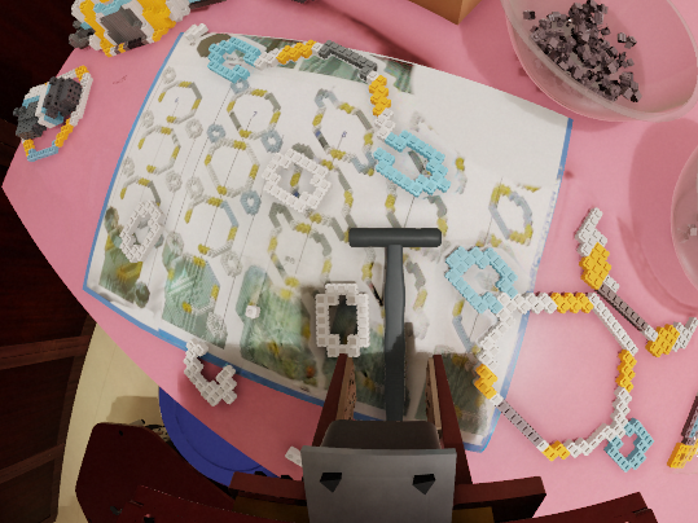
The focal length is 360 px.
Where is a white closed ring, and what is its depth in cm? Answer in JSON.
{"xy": [276, 192], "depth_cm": 19.3}
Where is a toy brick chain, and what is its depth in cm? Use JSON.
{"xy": [293, 53], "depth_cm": 20.1}
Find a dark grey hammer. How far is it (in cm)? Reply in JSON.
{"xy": [363, 237], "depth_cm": 18.7}
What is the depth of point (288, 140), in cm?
20.3
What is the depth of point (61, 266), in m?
0.20
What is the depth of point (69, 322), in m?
0.67
